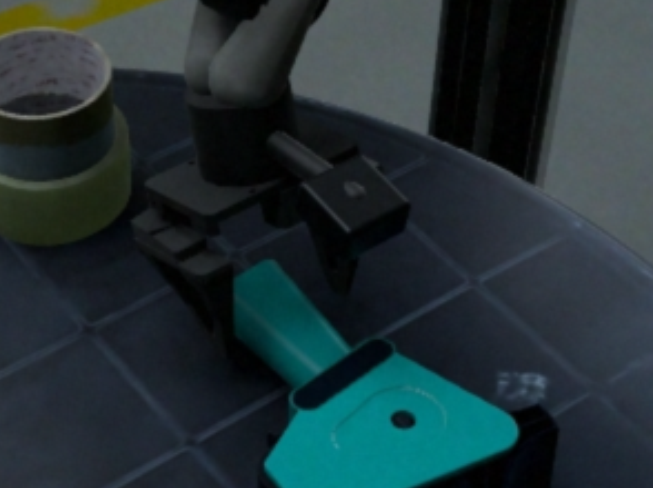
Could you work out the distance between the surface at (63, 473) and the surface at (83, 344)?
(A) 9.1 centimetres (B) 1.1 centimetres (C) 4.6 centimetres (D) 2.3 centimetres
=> (A)
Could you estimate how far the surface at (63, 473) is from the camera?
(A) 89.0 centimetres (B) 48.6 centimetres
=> (A)
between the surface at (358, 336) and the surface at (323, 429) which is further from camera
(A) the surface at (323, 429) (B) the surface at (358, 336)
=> (B)
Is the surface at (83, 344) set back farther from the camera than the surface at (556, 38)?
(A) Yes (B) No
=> (B)
